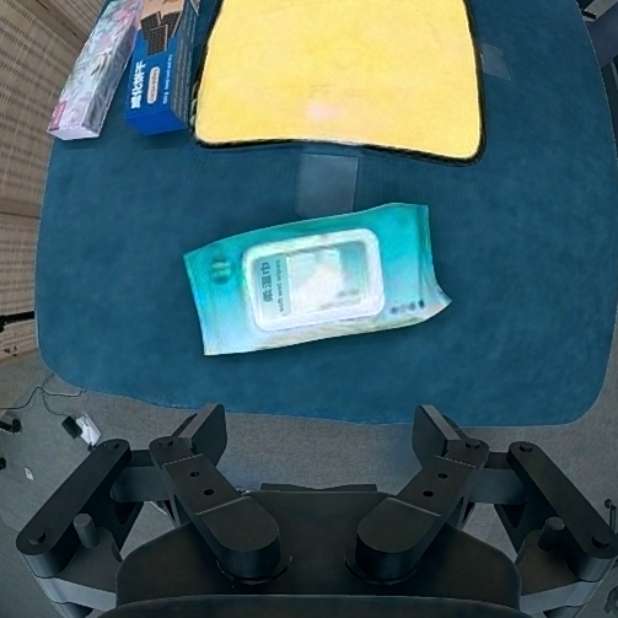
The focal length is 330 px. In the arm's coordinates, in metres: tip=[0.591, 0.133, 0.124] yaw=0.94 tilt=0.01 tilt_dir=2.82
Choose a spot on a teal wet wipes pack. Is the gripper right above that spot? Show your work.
Teal wet wipes pack: pixel (257, 288)
Going straight down, the gripper lands at: (320, 351)
Error right in the picture ~ -0.047 m
Error up in the picture ~ 0.058 m
Picture right, in the arm's axes = (cos(yaw), sin(yaw)) = (cos(0.94), sin(0.94)) = (0.590, 0.808)
Picture up, in the arm's axes = (-sin(yaw), cos(yaw)) = (-0.808, 0.590)
Move = error right * picture right + error up * picture up = -0.047 * (0.590, 0.808) + 0.058 * (-0.808, 0.590) = (-0.075, -0.004) m
Target = tip + move = (0.591, 0.133) + (-0.075, -0.004) = (0.516, 0.129) m
Length of the move = sqrt((-0.075)**2 + (-0.004)**2) = 0.075 m
Lined up (within 0.02 m)? 0.075 >= 0.02, so no
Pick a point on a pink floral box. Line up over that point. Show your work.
Pink floral box: pixel (75, 102)
Going straight down, the gripper lands at: (320, 351)
Error right in the picture ~ -0.263 m
Error up in the picture ~ 0.274 m
Picture right, in the arm's axes = (cos(yaw), sin(yaw)) = (cos(0.94), sin(0.94)) = (0.590, 0.808)
Picture up, in the arm's axes = (-sin(yaw), cos(yaw)) = (-0.808, 0.590)
Move = error right * picture right + error up * picture up = -0.263 * (0.590, 0.808) + 0.274 * (-0.808, 0.590) = (-0.377, -0.051) m
Target = tip + move = (0.591, 0.133) + (-0.377, -0.051) = (0.214, 0.082) m
Length of the move = sqrt((-0.377)**2 + (-0.051)**2) = 0.380 m
Lined up before the move (within 0.02 m)? 0.380 >= 0.02, so no
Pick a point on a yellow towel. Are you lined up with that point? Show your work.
Yellow towel: pixel (269, 39)
Going straight down, the gripper lands at: (320, 351)
Error right in the picture ~ -0.055 m
Error up in the picture ~ 0.328 m
Picture right, in the arm's axes = (cos(yaw), sin(yaw)) = (cos(0.94), sin(0.94)) = (0.590, 0.808)
Picture up, in the arm's axes = (-sin(yaw), cos(yaw)) = (-0.808, 0.590)
Move = error right * picture right + error up * picture up = -0.055 * (0.590, 0.808) + 0.328 * (-0.808, 0.590) = (-0.297, 0.149) m
Target = tip + move = (0.591, 0.133) + (-0.297, 0.149) = (0.294, 0.282) m
Length of the move = sqrt((-0.297)**2 + 0.149**2) = 0.332 m
Lined up (within 0.02 m)? 0.332 >= 0.02, so no
